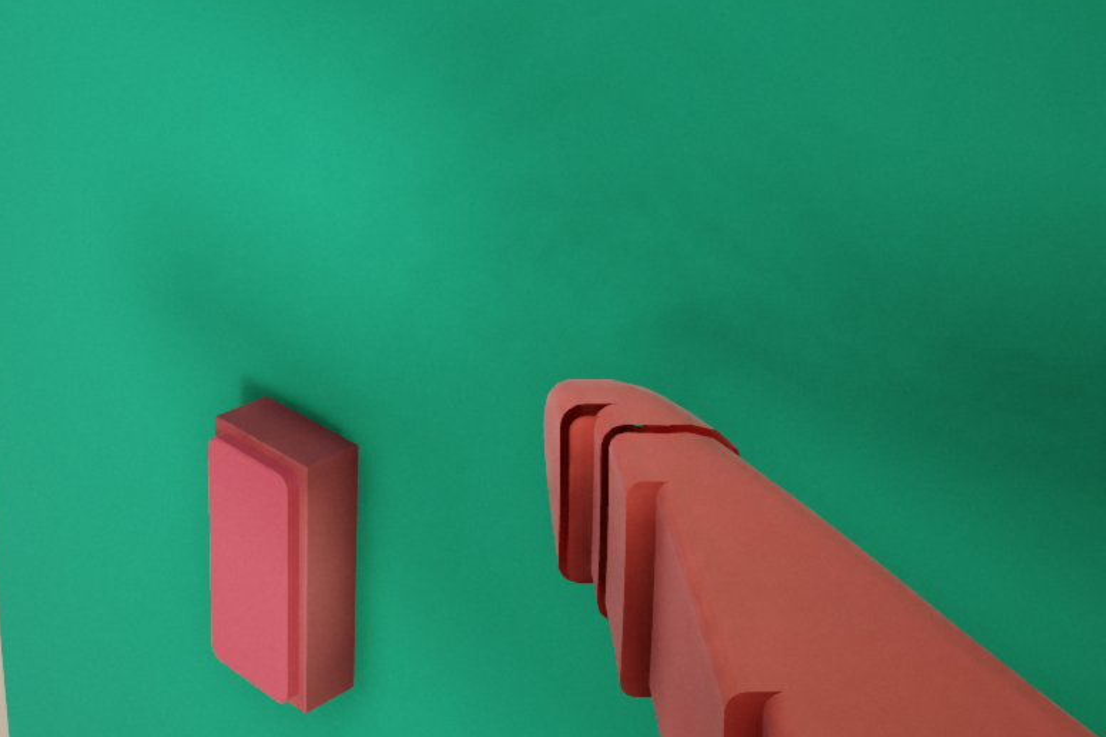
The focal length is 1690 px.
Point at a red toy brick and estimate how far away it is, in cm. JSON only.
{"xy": [301, 647], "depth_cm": 18.9}
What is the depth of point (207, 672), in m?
0.22
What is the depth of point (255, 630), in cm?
19.1
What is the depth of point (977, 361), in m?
0.13
